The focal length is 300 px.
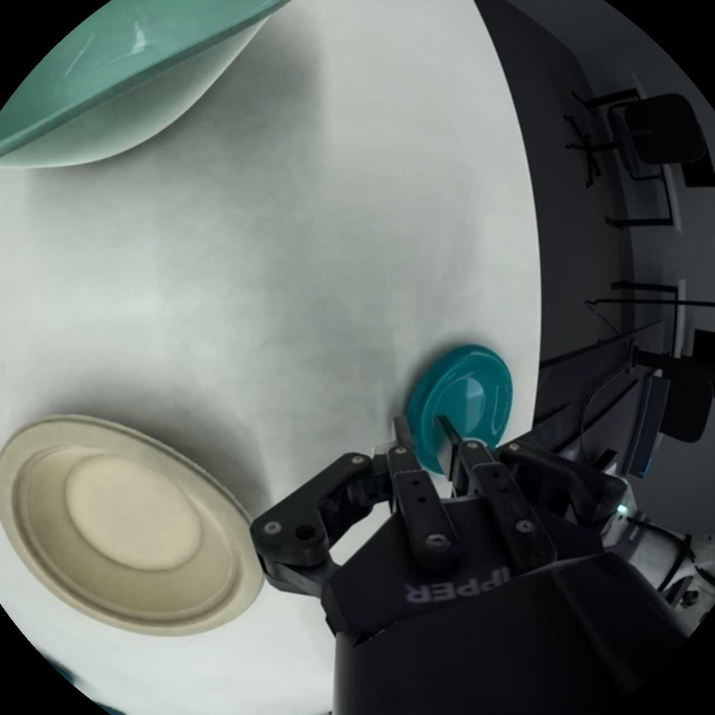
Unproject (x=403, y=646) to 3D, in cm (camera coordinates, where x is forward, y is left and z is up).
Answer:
(2.9, -0.7, -4.3)

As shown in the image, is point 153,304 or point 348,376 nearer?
point 153,304

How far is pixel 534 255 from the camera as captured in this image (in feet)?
0.71

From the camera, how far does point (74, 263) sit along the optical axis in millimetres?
93

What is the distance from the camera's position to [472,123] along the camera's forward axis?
17.0 centimetres

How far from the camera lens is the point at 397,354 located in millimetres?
174

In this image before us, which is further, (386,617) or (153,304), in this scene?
(153,304)

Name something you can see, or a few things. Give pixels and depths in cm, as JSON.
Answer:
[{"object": "beige bowl", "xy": [63, 497], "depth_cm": 9.9}]

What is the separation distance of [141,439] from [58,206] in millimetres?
126

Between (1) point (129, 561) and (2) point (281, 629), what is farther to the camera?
(2) point (281, 629)

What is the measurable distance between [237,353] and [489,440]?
0.19 meters

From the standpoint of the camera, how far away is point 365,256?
6.11 inches

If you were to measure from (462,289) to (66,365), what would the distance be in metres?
0.24

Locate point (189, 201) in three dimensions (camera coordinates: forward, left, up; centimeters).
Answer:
(11.3, 8.0, 7.4)

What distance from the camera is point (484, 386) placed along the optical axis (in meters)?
0.21

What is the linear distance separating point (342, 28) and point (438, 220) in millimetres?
163

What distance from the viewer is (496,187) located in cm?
18.8

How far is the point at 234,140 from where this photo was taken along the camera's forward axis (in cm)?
11.4
